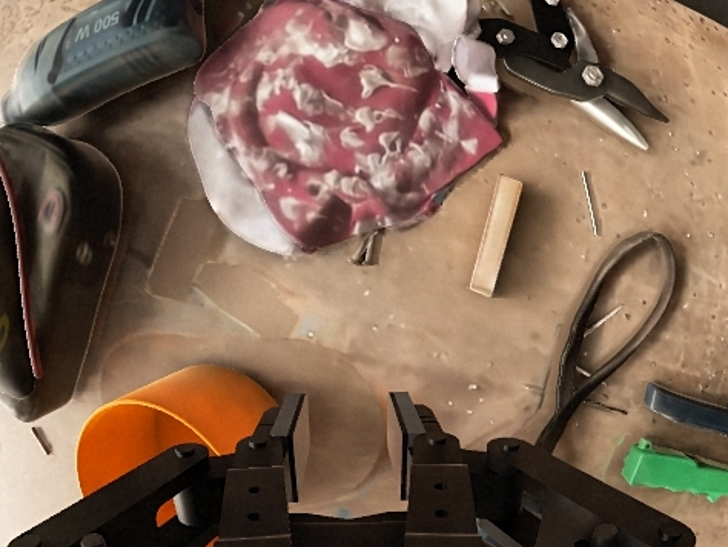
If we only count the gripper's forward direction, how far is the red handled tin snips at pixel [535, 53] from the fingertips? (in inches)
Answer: About 3.5 inches along the axis.
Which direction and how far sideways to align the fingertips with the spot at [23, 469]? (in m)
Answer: Estimate: 0.322 meters to the left.
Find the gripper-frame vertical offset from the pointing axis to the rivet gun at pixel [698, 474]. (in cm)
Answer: The up/down offset of the rivet gun at pixel [698, 474] from the tool axis, in the tool frame, is 7.7 centimeters down.
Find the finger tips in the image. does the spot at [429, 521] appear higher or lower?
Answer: The spot at [429, 521] is lower in the image.
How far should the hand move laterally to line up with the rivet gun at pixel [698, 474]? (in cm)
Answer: For the rivet gun at pixel [698, 474]: 22.9 centimeters to the right.
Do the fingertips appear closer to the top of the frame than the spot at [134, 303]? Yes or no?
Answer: No.
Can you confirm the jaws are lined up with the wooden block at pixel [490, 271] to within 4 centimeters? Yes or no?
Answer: no
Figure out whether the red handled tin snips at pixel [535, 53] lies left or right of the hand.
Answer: My answer: right.
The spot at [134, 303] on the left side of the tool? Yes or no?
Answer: yes
